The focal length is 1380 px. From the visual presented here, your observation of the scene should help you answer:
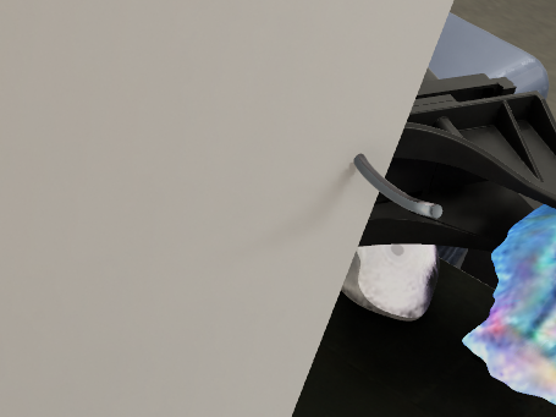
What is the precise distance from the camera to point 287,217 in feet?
1.441

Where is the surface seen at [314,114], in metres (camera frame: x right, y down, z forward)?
(0.011, -0.028, 0.419)

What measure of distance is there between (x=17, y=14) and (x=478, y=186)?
460 millimetres

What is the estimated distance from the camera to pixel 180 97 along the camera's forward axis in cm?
38.7

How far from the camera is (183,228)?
41.8 centimetres

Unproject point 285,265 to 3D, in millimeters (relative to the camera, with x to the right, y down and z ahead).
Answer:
(2, 19, 453)

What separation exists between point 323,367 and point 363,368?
24 mm

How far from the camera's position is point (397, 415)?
2.350 ft

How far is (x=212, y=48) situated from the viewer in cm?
38.3

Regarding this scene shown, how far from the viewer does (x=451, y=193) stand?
0.758 meters

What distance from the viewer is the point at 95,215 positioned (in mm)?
396

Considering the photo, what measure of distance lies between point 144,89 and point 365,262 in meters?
0.424

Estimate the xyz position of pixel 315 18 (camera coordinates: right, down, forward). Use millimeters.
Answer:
(11, -54, 396)

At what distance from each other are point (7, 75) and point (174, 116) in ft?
0.178

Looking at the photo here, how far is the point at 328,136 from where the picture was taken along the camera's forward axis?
1.402ft

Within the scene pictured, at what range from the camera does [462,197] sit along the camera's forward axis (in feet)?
2.477
